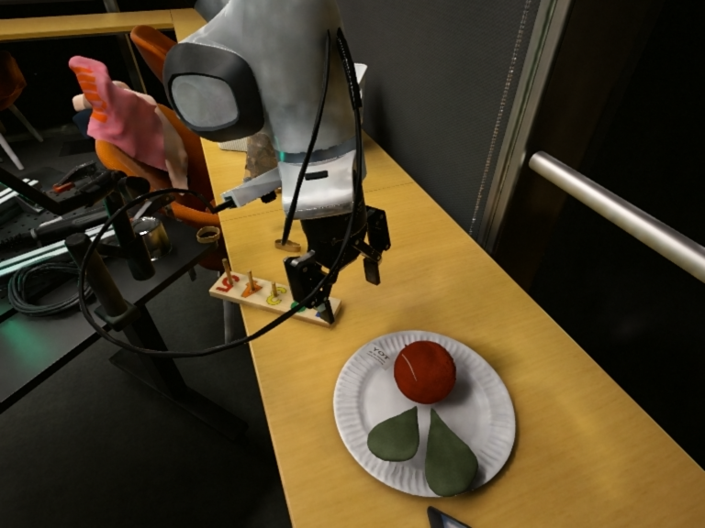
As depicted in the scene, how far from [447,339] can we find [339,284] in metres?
0.207

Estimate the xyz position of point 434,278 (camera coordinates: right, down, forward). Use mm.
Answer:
(145, 25, 694)

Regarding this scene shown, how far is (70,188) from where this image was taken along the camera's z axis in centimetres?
89.1

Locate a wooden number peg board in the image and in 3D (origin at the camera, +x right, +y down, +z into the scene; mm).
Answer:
[251, 289], at (-167, 42, 650)

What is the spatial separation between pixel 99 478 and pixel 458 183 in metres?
1.282

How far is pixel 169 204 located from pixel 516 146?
0.695m

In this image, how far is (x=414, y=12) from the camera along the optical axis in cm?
88.0

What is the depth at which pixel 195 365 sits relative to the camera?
4.686 feet

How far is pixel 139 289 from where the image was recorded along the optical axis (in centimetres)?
67.0

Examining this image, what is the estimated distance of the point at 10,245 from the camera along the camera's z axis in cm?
72.3

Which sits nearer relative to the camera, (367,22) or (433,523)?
(433,523)

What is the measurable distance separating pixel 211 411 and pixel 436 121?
102.7cm

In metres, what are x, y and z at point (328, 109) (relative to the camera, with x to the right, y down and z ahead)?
(-0.021, -0.133, 0.339)

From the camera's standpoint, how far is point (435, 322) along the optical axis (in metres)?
0.619

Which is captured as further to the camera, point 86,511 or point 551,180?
point 86,511

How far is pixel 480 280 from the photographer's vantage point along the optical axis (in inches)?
27.15

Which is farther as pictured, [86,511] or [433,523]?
[86,511]

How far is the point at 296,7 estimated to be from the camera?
0.293 metres
